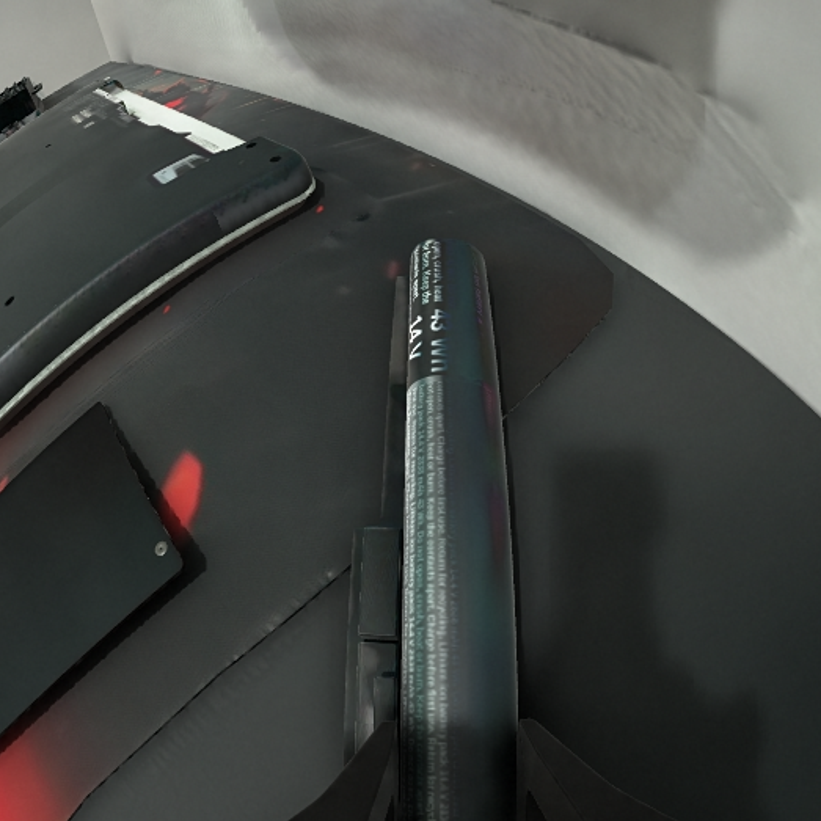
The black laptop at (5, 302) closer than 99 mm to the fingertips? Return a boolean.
False

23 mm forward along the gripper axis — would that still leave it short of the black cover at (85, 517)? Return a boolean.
True

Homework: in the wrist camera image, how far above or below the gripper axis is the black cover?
34 mm up.

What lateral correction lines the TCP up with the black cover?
106 mm left.

